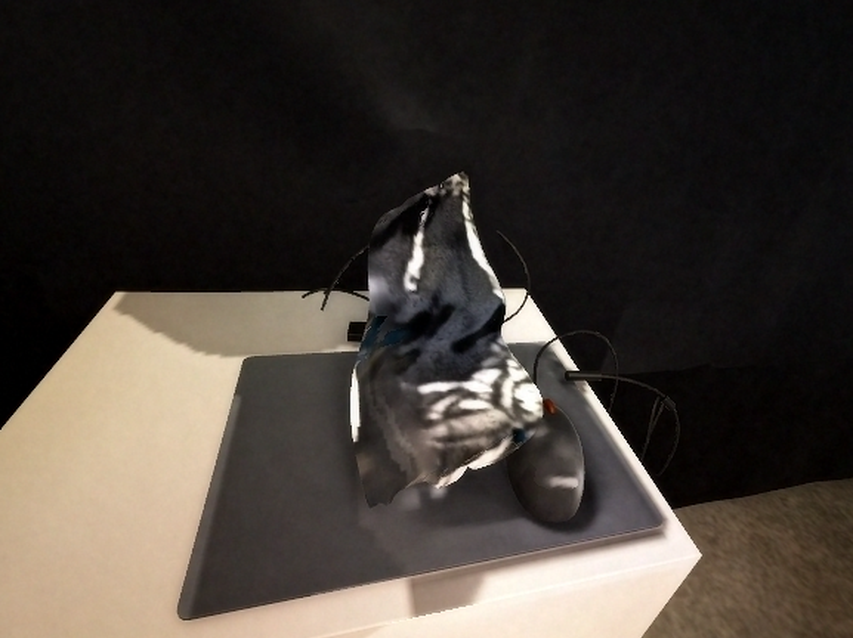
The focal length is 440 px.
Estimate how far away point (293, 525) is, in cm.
28.3
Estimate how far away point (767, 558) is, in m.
1.019
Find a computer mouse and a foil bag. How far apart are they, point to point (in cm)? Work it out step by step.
Computer mouse: pixel (540, 474), depth ≈ 31.0 cm
Foil bag: pixel (451, 380), depth ≈ 35.0 cm
Difference in the image plane ≈ 8.9 cm
Depth difference = 35.0 − 31.0 = 4.0 cm
Straight-line distance = √(difference in the image plane² + depth difference²) = √(8.9² + 4.0²) = 9.8 cm
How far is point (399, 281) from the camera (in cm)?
37.4
